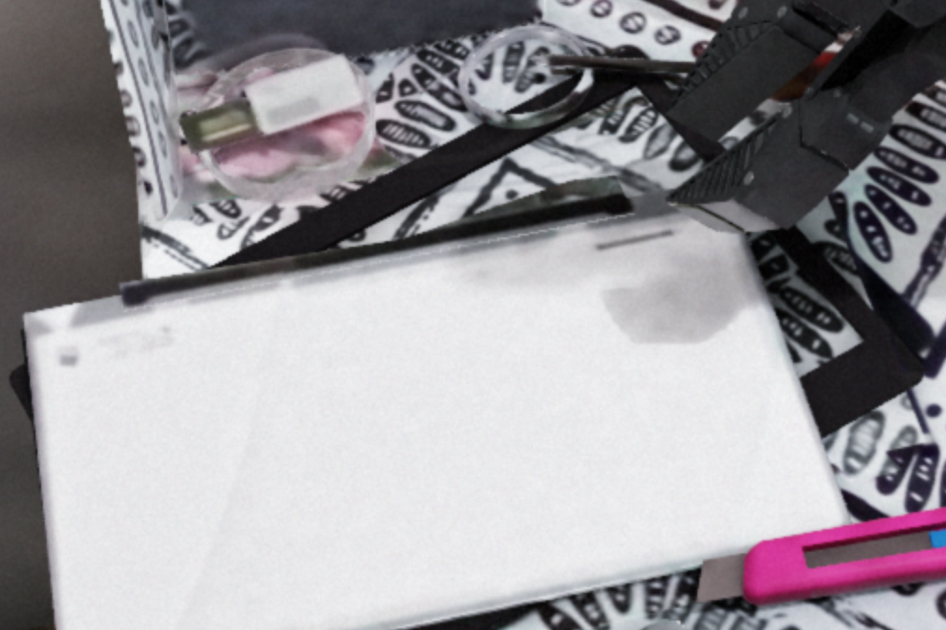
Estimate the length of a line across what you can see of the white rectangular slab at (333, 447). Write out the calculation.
Physical span ≈ 31.5 cm
Edges: (45, 532), (777, 318)
Span in the image = sqrt((777 - 45)^2 + (532 - 318)^2) = 763 px
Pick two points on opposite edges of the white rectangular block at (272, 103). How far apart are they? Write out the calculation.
Physical span ≈ 8.5 cm
Edges: (183, 132), (354, 78)
Span in the image = sqrt((354 - 183)^2 + (132 - 78)^2) = 179 px
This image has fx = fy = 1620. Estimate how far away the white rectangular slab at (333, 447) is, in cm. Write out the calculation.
Depth = focal length * physical span / span in the image = 1620 * 31.5 / 763 = 66.9 cm
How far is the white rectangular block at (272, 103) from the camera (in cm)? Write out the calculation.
Depth = focal length * physical span / span in the image = 1620 * 8.5 / 179 = 76.9 cm
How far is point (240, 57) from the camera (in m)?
0.796
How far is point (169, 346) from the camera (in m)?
0.711
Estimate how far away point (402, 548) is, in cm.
63.9
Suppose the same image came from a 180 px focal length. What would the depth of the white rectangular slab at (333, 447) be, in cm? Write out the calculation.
Depth = focal length * physical span / span in the image = 180 * 31.5 / 763 = 7.4 cm
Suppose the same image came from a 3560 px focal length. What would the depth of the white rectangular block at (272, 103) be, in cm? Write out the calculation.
Depth = focal length * physical span / span in the image = 3560 * 8.5 / 179 = 169.1 cm
